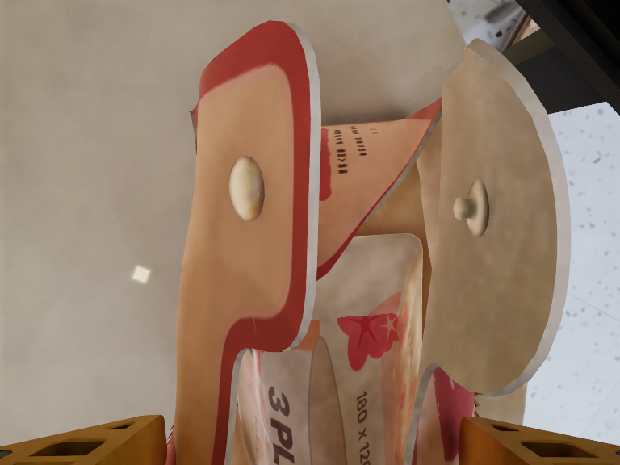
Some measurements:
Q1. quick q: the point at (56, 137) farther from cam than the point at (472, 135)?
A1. Yes

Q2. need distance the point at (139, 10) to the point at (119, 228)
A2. 10.1 centimetres

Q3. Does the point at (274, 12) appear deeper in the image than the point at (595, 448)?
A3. Yes

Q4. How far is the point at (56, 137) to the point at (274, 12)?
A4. 11.8 centimetres

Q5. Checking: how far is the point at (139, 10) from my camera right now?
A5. 18.0 centimetres

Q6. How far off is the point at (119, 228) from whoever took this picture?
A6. 19.6 centimetres

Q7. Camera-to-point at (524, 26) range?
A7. 83.6 centimetres

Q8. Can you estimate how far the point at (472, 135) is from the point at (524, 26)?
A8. 97.3 centimetres

